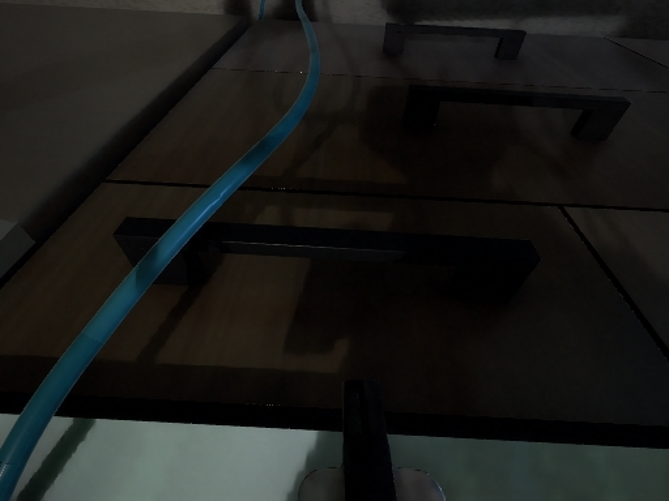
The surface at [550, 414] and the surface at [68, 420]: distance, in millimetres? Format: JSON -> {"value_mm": 207}
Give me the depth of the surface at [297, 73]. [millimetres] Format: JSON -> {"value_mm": 461}
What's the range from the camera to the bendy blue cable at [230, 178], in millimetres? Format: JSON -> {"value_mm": 144}
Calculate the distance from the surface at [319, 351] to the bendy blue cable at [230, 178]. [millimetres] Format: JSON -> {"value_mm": 96}
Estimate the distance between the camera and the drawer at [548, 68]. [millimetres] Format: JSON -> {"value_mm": 523}
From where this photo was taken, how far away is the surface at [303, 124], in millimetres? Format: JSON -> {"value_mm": 348}
